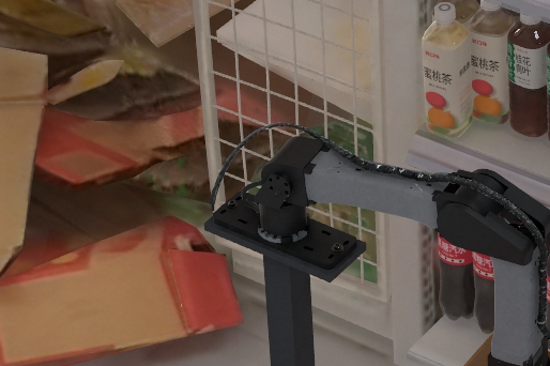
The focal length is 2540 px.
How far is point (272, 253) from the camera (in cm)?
340.0
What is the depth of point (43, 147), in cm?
426.3
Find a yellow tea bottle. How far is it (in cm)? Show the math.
Location: (448, 54)
Edge pixels: (423, 80), (471, 78)
Span in pixels = sqrt((471 - 423)**2 + (80 - 78)**2) = 48 px
Physical span ~ 6.8 cm
Distance = focal length * physical span / span in pixels = 2540 * 6.8 / 48 = 359.8 cm
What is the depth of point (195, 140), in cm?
417.4
